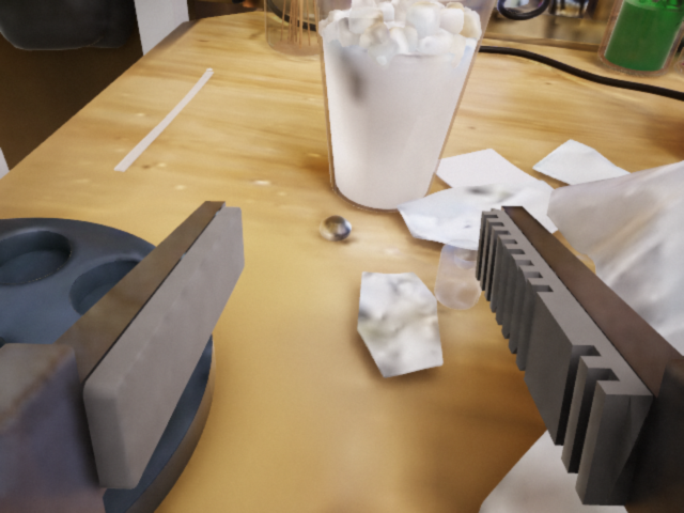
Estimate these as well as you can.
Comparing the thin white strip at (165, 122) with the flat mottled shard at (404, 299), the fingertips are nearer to the flat mottled shard.
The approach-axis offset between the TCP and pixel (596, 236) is five inches.
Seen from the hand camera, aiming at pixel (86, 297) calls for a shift down.
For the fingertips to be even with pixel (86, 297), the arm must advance five inches.
